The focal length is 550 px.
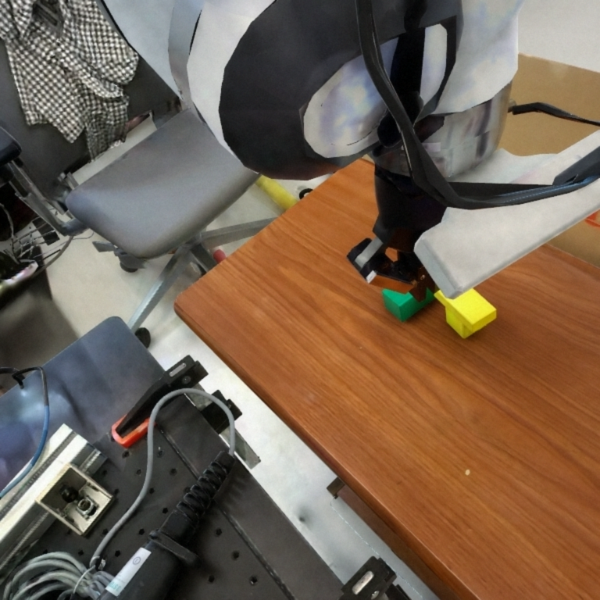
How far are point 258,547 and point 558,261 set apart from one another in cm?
42.2

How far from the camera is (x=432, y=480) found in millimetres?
482

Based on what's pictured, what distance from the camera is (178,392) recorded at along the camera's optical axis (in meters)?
0.533

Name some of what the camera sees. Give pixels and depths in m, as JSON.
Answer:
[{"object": "black handheld controller", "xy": [162, 567], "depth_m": 0.421}]

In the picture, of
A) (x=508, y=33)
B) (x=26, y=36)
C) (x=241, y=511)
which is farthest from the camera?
(x=26, y=36)

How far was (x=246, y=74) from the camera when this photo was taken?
199 mm

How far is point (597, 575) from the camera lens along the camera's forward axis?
0.409 metres

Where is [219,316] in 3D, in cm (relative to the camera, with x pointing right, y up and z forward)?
(-9.7, -1.9, 66.6)

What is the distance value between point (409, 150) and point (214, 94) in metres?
0.077

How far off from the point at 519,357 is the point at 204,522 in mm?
330

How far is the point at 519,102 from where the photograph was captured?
2.078ft

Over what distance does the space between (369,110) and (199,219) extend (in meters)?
1.015

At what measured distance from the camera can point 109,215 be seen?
1265mm

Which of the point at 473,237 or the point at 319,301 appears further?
the point at 319,301

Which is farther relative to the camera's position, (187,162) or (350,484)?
(187,162)

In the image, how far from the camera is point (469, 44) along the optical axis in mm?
249

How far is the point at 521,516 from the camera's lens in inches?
17.56

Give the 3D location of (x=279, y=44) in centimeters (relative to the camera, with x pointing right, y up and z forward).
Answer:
(-0.7, 8.9, 19.1)
